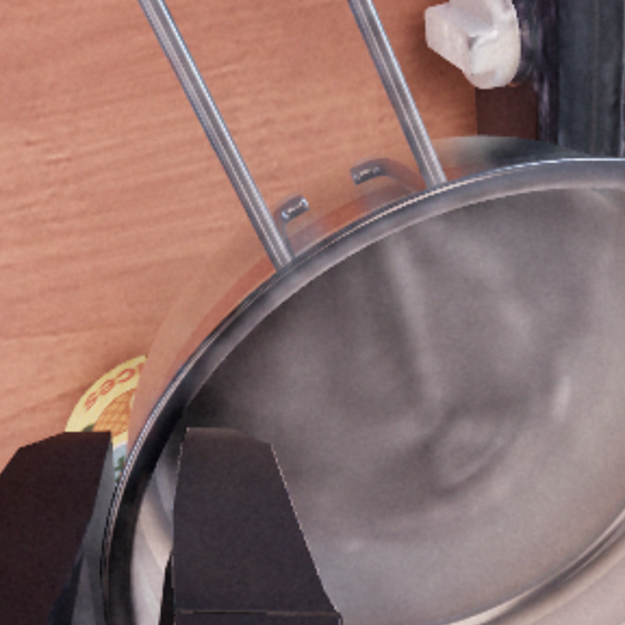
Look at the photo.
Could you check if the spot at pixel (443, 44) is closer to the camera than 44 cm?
yes
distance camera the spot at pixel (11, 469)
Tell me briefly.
Somewhere near 9.7 cm.
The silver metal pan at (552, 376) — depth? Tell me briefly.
Looks like 13.3 cm.
